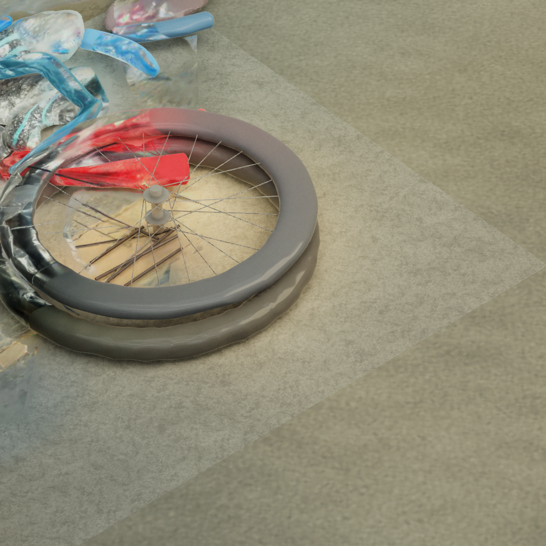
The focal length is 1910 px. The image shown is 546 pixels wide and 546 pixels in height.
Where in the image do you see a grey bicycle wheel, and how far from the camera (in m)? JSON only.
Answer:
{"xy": [68, 143], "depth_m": 4.170}

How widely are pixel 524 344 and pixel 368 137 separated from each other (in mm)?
740

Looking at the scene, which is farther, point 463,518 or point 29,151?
point 29,151

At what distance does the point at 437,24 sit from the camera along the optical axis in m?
4.660

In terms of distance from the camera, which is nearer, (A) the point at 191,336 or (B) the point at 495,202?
(A) the point at 191,336

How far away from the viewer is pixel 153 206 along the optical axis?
4017 millimetres

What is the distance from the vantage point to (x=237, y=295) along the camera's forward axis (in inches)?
150.01

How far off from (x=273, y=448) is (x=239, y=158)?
2.711ft

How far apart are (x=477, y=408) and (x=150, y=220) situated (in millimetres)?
835

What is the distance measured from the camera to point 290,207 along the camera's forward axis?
13.111 ft

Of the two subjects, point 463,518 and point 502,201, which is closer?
point 463,518

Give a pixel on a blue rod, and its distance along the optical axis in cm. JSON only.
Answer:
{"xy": [171, 29], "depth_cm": 453.2}

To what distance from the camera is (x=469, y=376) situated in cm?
374.5

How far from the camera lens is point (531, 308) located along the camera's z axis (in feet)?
12.758

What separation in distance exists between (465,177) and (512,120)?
0.240 meters

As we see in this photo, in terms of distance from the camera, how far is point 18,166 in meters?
4.119

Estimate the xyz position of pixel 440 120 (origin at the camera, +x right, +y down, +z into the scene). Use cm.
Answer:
(38.4, -35.0, 437.0)

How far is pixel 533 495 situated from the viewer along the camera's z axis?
3.509m

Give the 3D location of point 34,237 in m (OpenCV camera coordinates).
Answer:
(-0.492, -0.073, 3.942)
